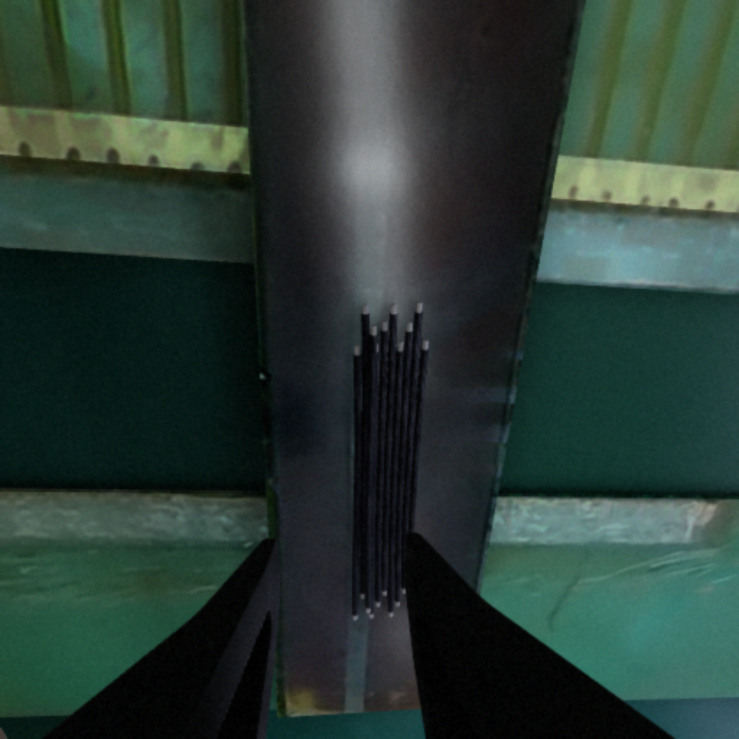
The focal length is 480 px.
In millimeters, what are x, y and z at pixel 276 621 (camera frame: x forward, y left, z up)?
(104, 20, -54)

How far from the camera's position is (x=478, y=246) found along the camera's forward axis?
0.117m

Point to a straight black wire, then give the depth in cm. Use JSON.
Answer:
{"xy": [404, 533], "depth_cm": 14.7}

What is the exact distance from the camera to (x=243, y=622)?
74 mm

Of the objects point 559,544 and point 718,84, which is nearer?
point 718,84

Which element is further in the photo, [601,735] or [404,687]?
[404,687]

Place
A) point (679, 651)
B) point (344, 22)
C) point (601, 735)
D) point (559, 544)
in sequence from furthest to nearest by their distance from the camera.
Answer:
point (679, 651), point (559, 544), point (344, 22), point (601, 735)

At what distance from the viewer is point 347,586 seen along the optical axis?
157 millimetres

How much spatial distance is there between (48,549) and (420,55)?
0.172m

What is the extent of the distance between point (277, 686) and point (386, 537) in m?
0.078

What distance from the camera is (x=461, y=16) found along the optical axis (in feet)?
0.322

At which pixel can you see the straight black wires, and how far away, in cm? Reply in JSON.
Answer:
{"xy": [397, 427], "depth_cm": 13.2}

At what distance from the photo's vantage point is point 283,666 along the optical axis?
0.169 m

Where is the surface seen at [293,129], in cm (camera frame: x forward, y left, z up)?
(10.4, 1.6, 5.2)

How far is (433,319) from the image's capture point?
0.123m

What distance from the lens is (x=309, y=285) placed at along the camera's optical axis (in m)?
0.117

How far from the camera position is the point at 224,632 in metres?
0.068

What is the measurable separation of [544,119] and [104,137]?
9.7 cm

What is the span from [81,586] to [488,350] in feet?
0.489
